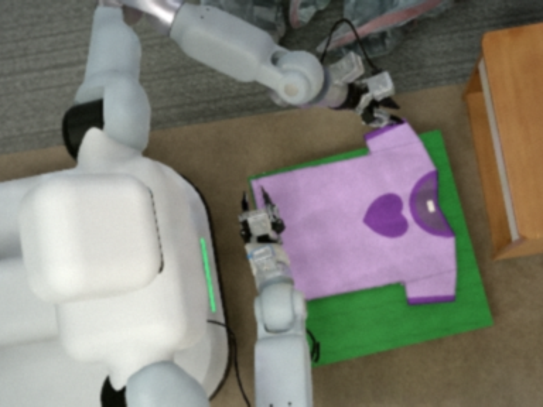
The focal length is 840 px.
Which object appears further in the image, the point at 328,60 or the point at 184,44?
the point at 328,60

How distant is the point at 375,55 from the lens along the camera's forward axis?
6.733 feet

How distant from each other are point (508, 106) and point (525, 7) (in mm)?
604

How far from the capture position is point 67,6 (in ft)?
7.180

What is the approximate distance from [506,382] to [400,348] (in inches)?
9.87

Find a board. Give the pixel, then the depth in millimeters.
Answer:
[340,327], 1892 millimeters

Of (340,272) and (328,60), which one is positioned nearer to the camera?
(340,272)

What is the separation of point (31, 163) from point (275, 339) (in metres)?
0.904

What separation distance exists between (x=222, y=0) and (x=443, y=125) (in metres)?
0.635

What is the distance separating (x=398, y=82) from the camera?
2.068m

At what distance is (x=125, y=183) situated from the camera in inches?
40.26

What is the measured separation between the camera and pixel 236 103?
2.102m

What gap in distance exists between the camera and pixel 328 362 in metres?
1.884

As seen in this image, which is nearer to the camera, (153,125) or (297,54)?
(297,54)

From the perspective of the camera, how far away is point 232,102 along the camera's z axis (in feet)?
6.902

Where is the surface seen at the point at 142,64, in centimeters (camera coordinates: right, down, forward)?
(-33.0, -35.5, 214.3)

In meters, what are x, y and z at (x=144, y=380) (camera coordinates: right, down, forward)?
(-0.183, 0.256, 1.213)

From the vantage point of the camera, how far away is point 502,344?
6.359ft
